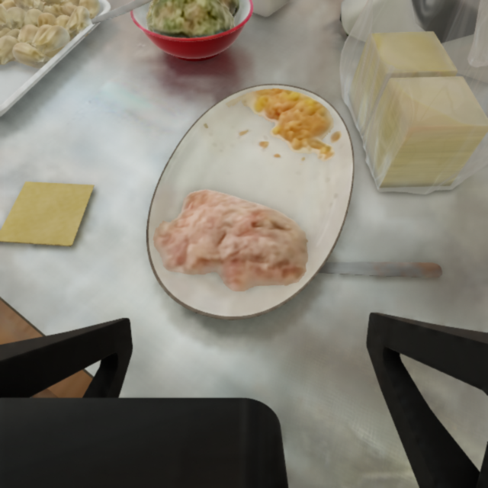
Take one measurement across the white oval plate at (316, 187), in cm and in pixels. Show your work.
Physical span ~ 19.9 cm
Edges: (168, 159), (336, 243)
Apparent span = sqrt((336 - 168)**2 + (243 - 159)**2) = 188 px
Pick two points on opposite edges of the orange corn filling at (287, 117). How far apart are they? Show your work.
Physical span ~ 6.8 cm
Edges: (274, 137), (304, 94)
Apparent span = sqrt((304 - 274)**2 + (137 - 94)**2) = 52 px
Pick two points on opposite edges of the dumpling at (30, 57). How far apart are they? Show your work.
Physical span ~ 2.6 cm
Edges: (28, 65), (34, 47)
Apparent span = sqrt((34 - 28)**2 + (65 - 47)**2) = 19 px
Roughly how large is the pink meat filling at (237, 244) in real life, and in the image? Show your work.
Physical span ~ 14.7 cm
Edges: (162, 221), (305, 266)
Apparent span = sqrt((305 - 162)**2 + (266 - 221)**2) = 150 px
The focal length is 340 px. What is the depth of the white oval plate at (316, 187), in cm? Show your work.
Depth = focal length * physical span / apparent span = 340 * 19.9 / 188 = 36.0 cm
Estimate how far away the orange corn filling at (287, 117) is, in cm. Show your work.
Depth = focal length * physical span / apparent span = 340 * 6.8 / 52 = 44.5 cm
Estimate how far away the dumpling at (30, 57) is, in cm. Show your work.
Depth = focal length * physical span / apparent span = 340 * 2.6 / 19 = 46.5 cm
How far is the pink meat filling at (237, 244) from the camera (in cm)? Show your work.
Depth = focal length * physical span / apparent span = 340 * 14.7 / 150 = 33.3 cm
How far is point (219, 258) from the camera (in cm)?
32.4
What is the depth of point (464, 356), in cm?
7.5
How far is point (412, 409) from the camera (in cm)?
10.1
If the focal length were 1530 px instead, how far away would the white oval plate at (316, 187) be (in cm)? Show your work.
Depth = focal length * physical span / apparent span = 1530 * 19.9 / 188 = 162.0 cm
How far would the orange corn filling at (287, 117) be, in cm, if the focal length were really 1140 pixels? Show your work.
Depth = focal length * physical span / apparent span = 1140 * 6.8 / 52 = 149.1 cm
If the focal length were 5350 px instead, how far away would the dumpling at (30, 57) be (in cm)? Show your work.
Depth = focal length * physical span / apparent span = 5350 * 2.6 / 19 = 732.1 cm
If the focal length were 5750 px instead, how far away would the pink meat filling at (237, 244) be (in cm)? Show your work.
Depth = focal length * physical span / apparent span = 5750 * 14.7 / 150 = 563.5 cm
